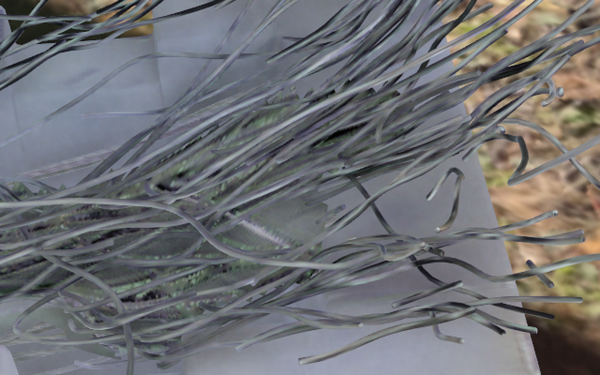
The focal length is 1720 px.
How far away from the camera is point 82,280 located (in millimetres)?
830

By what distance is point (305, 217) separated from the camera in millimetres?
795

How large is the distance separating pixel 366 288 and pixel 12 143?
0.818 ft

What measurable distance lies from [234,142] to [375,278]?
0.100 meters

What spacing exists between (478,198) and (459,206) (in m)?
0.011

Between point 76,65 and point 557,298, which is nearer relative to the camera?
point 557,298

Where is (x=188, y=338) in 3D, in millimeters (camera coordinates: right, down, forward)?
(-50, 68, 771)

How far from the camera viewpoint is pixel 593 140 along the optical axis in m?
0.640

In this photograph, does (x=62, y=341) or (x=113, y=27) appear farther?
(x=113, y=27)

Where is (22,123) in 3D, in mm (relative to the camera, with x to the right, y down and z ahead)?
(-152, -35, 943)

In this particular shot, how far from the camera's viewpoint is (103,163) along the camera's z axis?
818mm

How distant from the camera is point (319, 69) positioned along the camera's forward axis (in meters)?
0.838

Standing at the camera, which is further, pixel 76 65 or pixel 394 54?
pixel 76 65

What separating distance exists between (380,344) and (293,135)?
10.3 centimetres

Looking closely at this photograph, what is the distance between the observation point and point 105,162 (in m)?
0.819

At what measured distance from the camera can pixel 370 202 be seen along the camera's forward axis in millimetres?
767

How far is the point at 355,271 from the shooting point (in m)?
0.776
